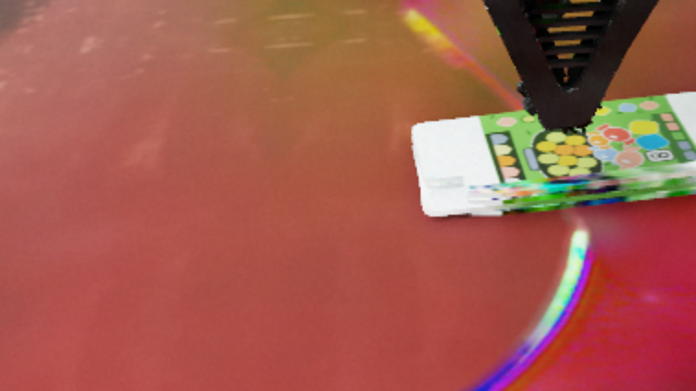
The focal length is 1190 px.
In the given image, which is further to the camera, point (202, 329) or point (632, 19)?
point (202, 329)

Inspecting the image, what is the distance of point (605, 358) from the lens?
0.356 meters

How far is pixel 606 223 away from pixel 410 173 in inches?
3.23

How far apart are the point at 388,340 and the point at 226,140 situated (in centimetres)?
15.3

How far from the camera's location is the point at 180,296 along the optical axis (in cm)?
40.6

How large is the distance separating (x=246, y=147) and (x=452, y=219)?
0.102m

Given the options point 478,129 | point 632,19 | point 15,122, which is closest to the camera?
point 632,19

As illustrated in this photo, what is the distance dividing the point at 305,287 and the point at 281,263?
0.018 m

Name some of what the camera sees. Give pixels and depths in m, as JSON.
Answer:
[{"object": "flat green box", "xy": [437, 204], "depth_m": 0.430}]

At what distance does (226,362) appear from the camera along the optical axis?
14.72 inches

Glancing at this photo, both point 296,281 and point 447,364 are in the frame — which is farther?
point 296,281

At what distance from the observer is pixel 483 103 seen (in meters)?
0.504

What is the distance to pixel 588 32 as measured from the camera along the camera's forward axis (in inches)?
14.26

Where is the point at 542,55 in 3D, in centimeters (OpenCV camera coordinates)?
(6.0, -4.3, 36.3)

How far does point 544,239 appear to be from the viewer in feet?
1.354

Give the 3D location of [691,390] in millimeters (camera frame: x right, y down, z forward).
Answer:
(100, 57, 340)

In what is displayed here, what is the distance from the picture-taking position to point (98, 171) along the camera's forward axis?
484 mm

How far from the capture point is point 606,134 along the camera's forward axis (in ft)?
1.485
